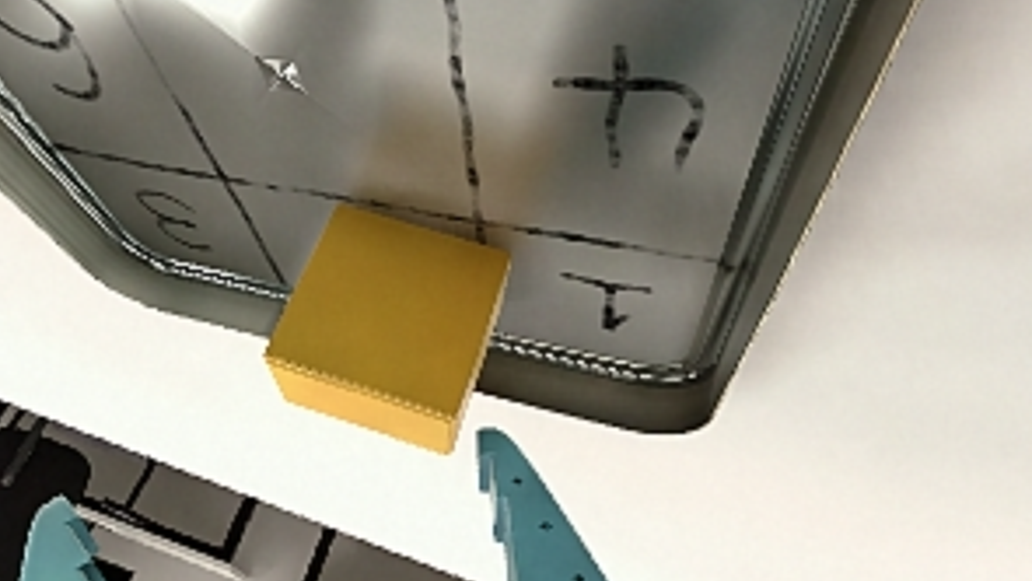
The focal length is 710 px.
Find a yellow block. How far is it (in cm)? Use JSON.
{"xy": [376, 351], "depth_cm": 13.8}
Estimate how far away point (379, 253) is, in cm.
14.8
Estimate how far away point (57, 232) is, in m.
0.193
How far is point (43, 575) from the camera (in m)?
0.108
